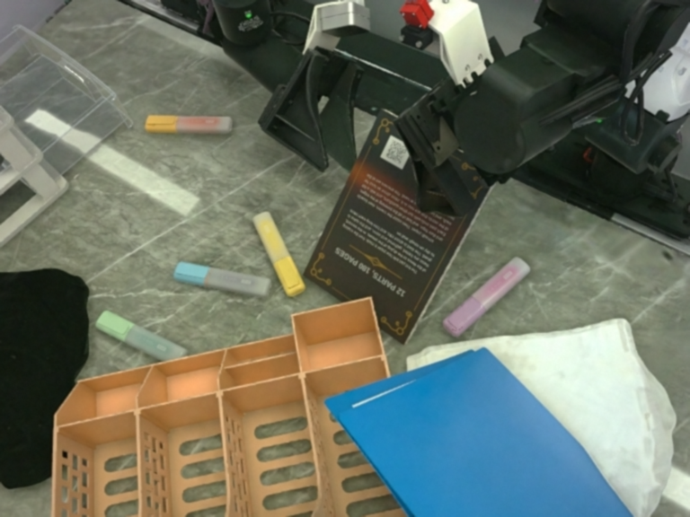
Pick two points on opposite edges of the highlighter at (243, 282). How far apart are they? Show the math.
Real size ≈ 7.6 cm
Endpoints: (208, 276), (270, 288)
Size in the image = √((270 - 208)² + (288 - 276)²) = 63 px
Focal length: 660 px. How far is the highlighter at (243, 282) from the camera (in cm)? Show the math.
Depth = focal length × real size / size in the image = 660 × 7.6 / 63 = 79.6 cm
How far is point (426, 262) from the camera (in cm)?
69.1
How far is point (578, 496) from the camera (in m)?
0.54
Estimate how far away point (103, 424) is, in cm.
64.3
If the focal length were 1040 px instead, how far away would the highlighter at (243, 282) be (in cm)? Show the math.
Depth = focal length × real size / size in the image = 1040 × 7.6 / 63 = 125.5 cm
